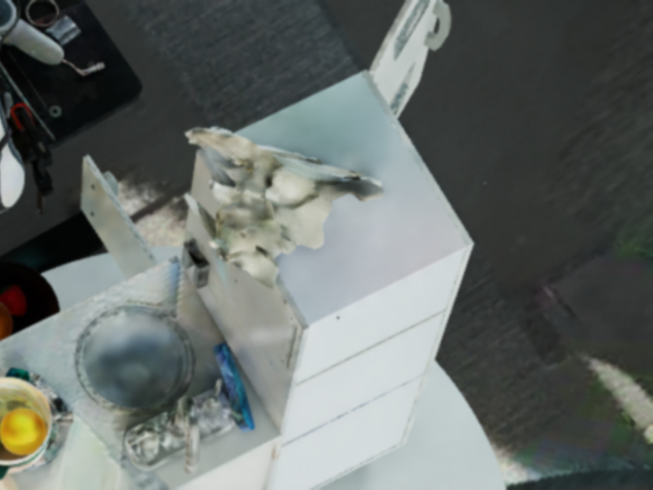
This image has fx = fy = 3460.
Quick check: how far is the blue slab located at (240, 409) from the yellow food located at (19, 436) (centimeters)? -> 30
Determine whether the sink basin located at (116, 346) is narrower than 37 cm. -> Yes
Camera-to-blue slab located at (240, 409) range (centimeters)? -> 470
